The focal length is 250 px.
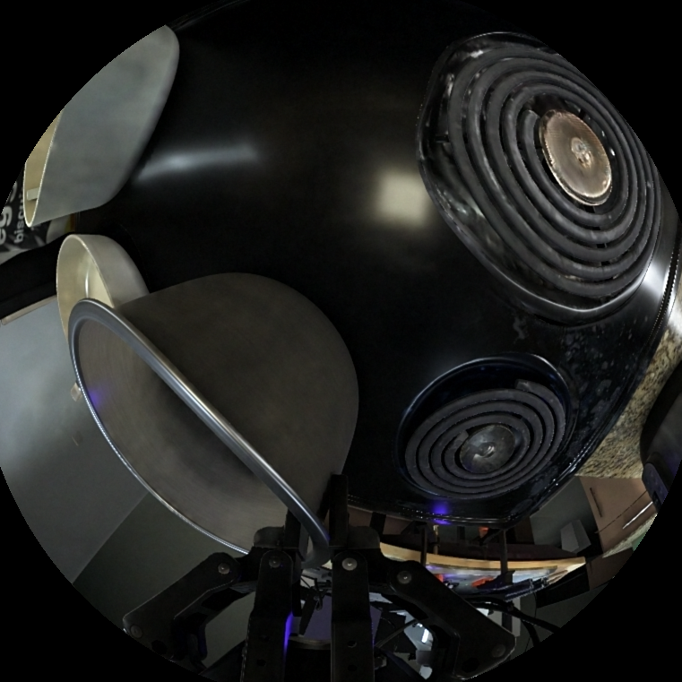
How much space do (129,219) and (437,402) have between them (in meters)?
0.359

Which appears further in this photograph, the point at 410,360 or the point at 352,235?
the point at 410,360

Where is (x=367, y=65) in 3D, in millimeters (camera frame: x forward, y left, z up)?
(88, -17, 175)

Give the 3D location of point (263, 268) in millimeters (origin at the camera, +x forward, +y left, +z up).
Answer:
(164, 54, 51)

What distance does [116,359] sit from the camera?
13.2 cm

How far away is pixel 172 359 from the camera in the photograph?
2.52 inches

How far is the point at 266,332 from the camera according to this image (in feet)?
0.336

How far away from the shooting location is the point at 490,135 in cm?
8.9

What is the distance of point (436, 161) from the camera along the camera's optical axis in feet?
0.408

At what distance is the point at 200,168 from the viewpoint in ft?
0.462

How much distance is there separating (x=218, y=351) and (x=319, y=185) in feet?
0.382

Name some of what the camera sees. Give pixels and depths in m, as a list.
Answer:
- metal bowl (267, 418): 0.077 m

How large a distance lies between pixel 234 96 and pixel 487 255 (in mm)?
216

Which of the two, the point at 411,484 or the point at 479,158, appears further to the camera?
the point at 411,484

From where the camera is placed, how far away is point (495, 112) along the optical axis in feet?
0.264

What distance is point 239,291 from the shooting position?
0.379 feet

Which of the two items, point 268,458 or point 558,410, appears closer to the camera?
point 268,458

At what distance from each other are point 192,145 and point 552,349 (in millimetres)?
317
